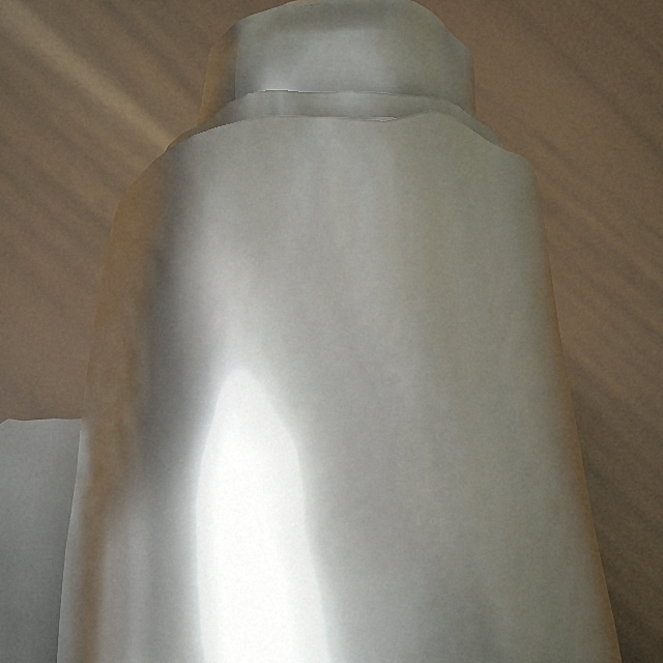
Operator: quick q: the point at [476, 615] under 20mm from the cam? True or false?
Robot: False
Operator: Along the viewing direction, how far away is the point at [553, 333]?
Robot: Roughly 73mm
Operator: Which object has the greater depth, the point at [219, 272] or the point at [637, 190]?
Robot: The point at [637, 190]
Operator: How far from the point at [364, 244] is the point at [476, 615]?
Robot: Roughly 30mm
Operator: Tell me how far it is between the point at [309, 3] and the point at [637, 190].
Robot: Roughly 157mm
